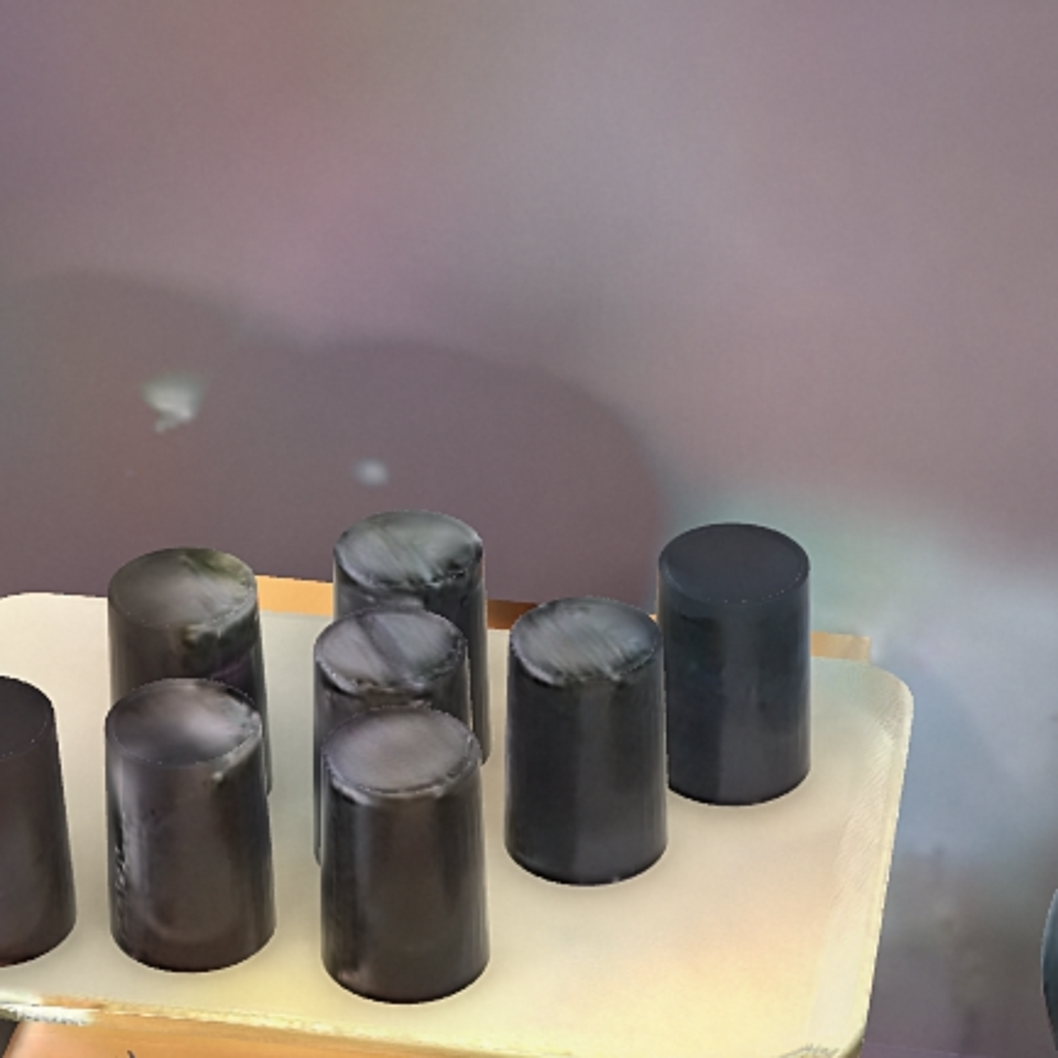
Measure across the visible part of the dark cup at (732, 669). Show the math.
True size: about 12.2 cm
Endpoints: (732, 522), (732, 805)
Size in the image = 805 - 522 = 283 px
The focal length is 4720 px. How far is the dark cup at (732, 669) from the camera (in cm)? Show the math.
Distance = focal length * true size / size in the image = 4720 * 12.2 / 283 = 203.5 cm
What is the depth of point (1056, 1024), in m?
1.867
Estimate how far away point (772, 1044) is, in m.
1.906
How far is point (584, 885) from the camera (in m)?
1.997
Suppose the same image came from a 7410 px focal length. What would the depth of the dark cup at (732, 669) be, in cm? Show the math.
Distance = focal length * true size / size in the image = 7410 * 12.2 / 283 = 319.4 cm
